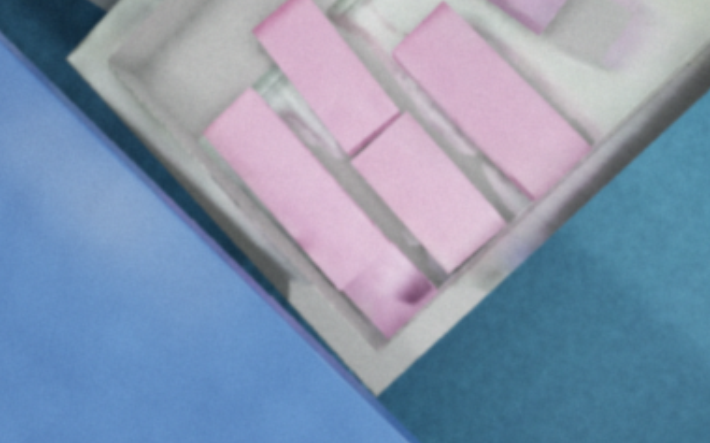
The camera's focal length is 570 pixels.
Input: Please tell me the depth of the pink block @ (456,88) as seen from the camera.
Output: About 48.8 centimeters
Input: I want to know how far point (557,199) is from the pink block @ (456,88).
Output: About 12.6 centimeters
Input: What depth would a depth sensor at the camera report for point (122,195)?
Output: About 40.5 centimeters
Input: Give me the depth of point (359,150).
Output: About 52.3 centimeters
